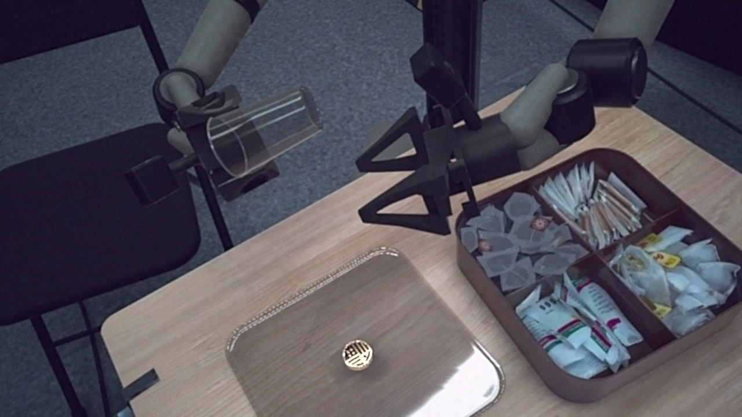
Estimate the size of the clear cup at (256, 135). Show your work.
Physical span ≈ 10.9 cm
Edges: (213, 152), (319, 113)
Span in pixels = √((319 - 213)² + (152 - 113)²) = 113 px
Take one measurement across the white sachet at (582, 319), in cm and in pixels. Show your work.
Physical span ≈ 10.7 cm
Edges: (554, 284), (619, 365)
Span in pixels = √((619 - 554)² + (365 - 284)²) = 104 px
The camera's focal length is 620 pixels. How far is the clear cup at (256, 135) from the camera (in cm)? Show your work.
Distance from the camera = focal length · physical span / span in pixels = 620 · 10.9 / 113 = 59.8 cm
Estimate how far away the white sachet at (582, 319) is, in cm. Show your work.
Distance from the camera = focal length · physical span / span in pixels = 620 · 10.7 / 104 = 63.8 cm
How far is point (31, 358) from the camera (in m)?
1.467
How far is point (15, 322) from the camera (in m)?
1.023
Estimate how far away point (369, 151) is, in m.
0.596
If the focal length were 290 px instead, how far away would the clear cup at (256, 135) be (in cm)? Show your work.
Distance from the camera = focal length · physical span / span in pixels = 290 · 10.9 / 113 = 28.0 cm
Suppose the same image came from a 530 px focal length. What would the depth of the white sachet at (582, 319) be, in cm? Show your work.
Distance from the camera = focal length · physical span / span in pixels = 530 · 10.7 / 104 = 54.5 cm
